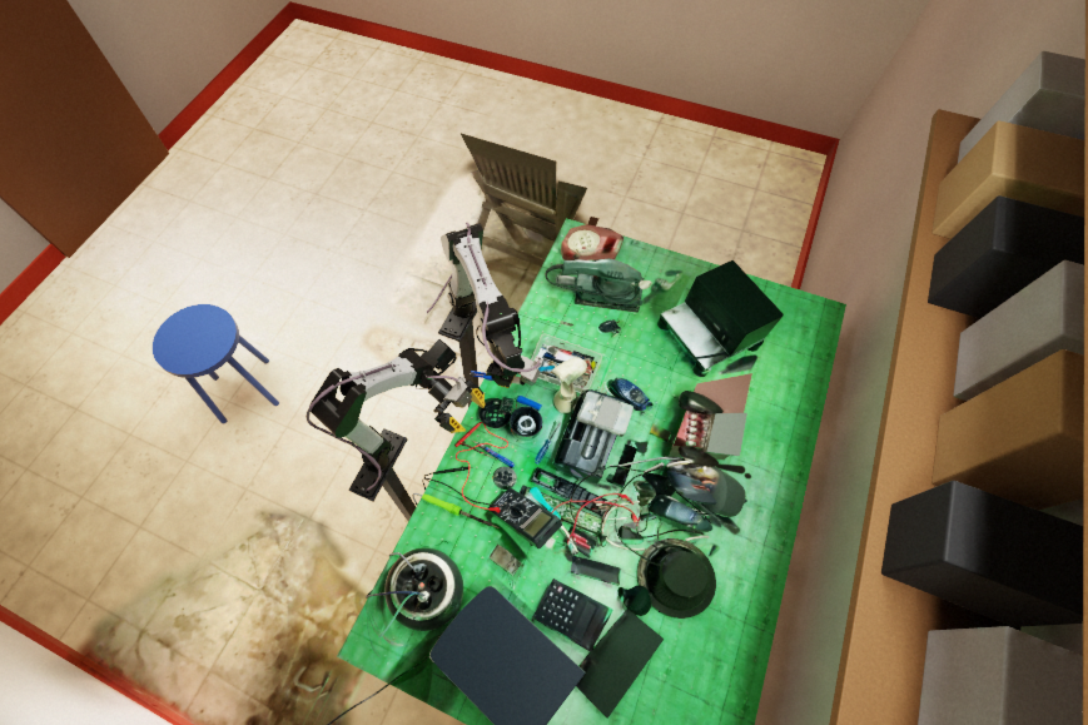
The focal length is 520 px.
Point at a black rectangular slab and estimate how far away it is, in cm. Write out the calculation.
Position in the image: (601, 676)
Edge pixels: (588, 698), (643, 621)
Size in the image = √((643 − 588)² + (698 − 621)²) = 95 px
Physical size ≈ 23.0 cm
Depth = focal length × physical size / size in the image = 520 × 23.0 / 95 = 125.9 cm
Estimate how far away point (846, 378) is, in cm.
165.1
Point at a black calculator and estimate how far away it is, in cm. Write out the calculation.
Position in the image: (576, 606)
Edge pixels: (542, 598), (602, 630)
Size in the image = √((602 − 542)² + (630 − 598)²) = 68 px
Physical size ≈ 16.5 cm
Depth = focal length × physical size / size in the image = 520 × 16.5 / 68 = 126.2 cm
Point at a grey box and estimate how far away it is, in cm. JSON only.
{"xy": [726, 426], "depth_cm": 130.8}
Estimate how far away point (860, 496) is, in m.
1.308
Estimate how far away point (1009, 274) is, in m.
0.875
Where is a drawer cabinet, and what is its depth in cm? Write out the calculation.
Position in the image: (485, 655)
Edge pixels: (453, 619), (554, 713)
Size in the image = √((554 − 453)² + (713 − 619)²) = 138 px
Physical size ≈ 27.4 cm
Depth = focal length × physical size / size in the image = 520 × 27.4 / 138 = 103.2 cm
